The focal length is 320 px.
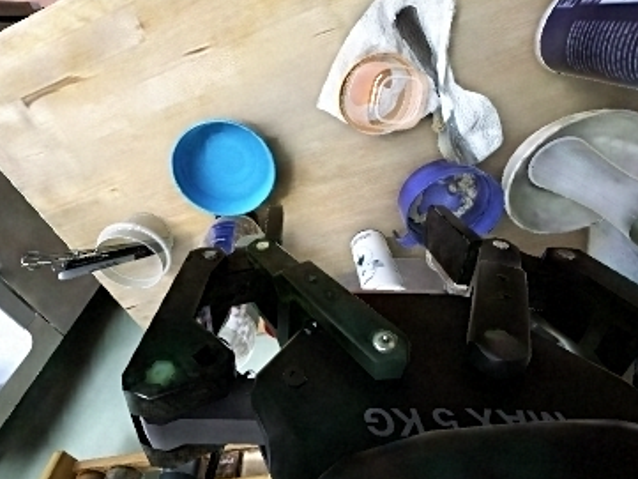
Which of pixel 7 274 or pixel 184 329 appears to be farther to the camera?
pixel 7 274

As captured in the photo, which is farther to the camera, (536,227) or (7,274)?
(7,274)

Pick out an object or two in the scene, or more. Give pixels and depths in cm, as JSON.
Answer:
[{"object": "clear plastic container", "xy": [145, 225], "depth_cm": 37.5}, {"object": "white hourglass-shaped utensil", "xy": [577, 175], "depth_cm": 35.7}, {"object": "blue plastic dish", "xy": [211, 159], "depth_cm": 36.4}, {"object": "clear cup", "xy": [386, 96], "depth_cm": 26.6}]

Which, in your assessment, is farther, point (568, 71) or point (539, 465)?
point (568, 71)

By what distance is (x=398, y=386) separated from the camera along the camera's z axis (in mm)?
75

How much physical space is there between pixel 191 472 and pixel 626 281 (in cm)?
23.8

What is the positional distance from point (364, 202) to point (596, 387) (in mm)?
357

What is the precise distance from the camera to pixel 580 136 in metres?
0.389

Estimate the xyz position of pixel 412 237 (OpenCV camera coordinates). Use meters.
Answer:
(0.105, -0.006, 0.405)

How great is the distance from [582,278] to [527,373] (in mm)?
51

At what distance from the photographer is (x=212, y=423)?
0.226 feet

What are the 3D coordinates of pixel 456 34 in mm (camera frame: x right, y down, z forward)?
(130, -205, 320)

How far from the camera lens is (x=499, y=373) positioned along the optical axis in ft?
0.251

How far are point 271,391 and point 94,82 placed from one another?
38.9cm

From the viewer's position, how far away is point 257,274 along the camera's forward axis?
0.367 feet

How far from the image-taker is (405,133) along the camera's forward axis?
1.232 ft

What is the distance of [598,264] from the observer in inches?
4.63

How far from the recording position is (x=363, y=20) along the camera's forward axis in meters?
0.290
